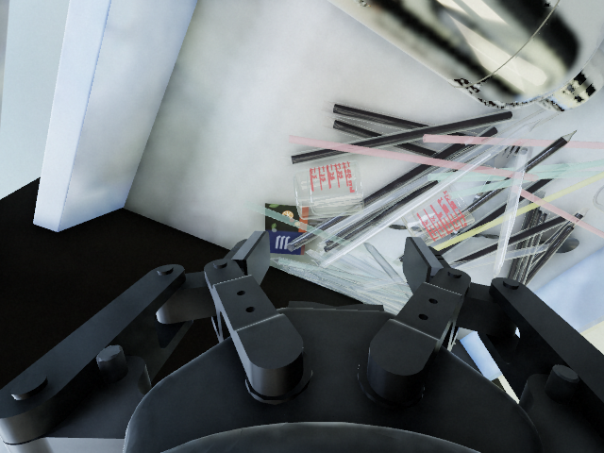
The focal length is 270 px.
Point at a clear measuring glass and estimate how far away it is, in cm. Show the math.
Position in the image: (335, 188)
Opposite edges: (294, 195), (362, 186)
Size in the image = √((362 - 294)² + (195 - 186)²) = 69 px
Actual size ≈ 5.2 cm
Distance = focal length · actual size / size in the image = 270 · 5.2 / 69 = 20.3 cm
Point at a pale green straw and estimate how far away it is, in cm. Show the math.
Position in the image: (318, 232)
Opposite edges: (243, 203), (349, 244)
Size in the image = √((349 - 243)² + (244 - 203)²) = 114 px
Actual size ≈ 10.8 cm
Distance = focal length · actual size / size in the image = 270 · 10.8 / 114 = 25.6 cm
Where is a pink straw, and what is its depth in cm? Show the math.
Position in the image: (298, 142)
Opposite edges: (288, 138), (463, 166)
Size in the image = √((463 - 288)² + (166 - 138)²) = 177 px
Actual size ≈ 14.0 cm
Distance = focal length · actual size / size in the image = 270 · 14.0 / 177 = 21.4 cm
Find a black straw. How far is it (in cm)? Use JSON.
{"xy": [551, 223], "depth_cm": 28.2}
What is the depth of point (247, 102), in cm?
19.6
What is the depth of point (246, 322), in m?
0.068
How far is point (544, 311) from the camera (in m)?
0.084
